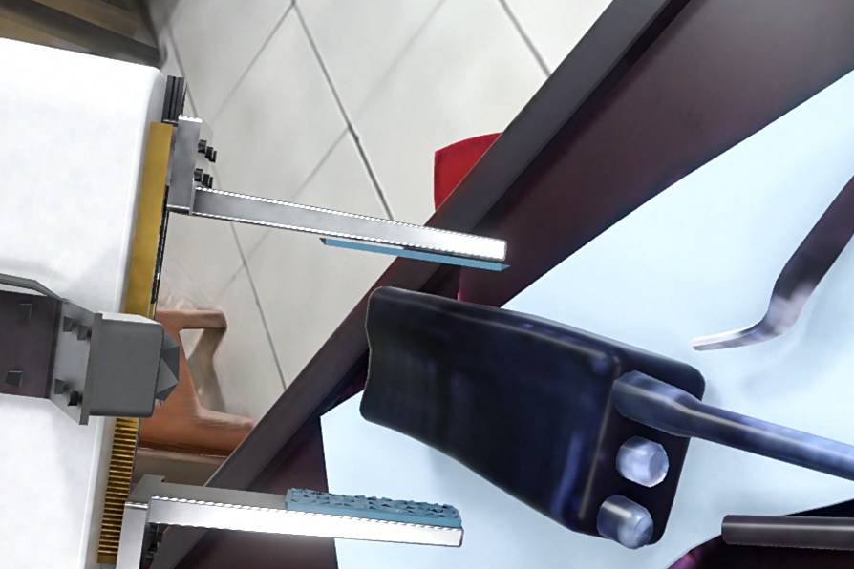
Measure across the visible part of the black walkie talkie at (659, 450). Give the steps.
True span ~ 5.5 cm
Edge pixels: (628, 548), (688, 363)
Span in pixels = sqrt((688 - 628)**2 + (548 - 363)**2) = 194 px
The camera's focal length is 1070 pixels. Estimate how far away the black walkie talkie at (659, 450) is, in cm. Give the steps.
Distance = focal length * true span / span in pixels = 1070 * 5.5 / 194 = 30.3 cm
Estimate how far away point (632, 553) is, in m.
0.32
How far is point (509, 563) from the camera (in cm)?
35.0
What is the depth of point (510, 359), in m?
0.31
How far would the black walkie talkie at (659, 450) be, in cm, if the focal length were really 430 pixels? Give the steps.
Distance = focal length * true span / span in pixels = 430 * 5.5 / 194 = 12.2 cm
